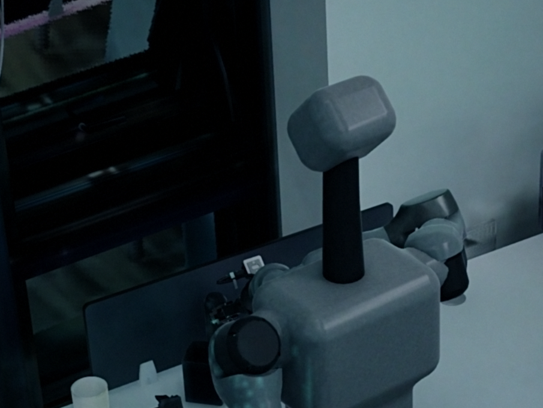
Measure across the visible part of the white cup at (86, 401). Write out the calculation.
Physical size ≈ 7.8 cm
Endpoints: (73, 403), (108, 399)
Size in pixels = sqrt((108 - 73)^2 + (403 - 399)^2) = 35 px
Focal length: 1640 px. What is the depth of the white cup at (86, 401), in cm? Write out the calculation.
Depth = focal length * physical size / size in pixels = 1640 * 7.8 / 35 = 365.5 cm
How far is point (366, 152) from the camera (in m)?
2.78
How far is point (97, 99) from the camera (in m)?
4.14
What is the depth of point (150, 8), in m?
4.07
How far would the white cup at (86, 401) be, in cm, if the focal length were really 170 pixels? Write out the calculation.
Depth = focal length * physical size / size in pixels = 170 * 7.8 / 35 = 37.9 cm
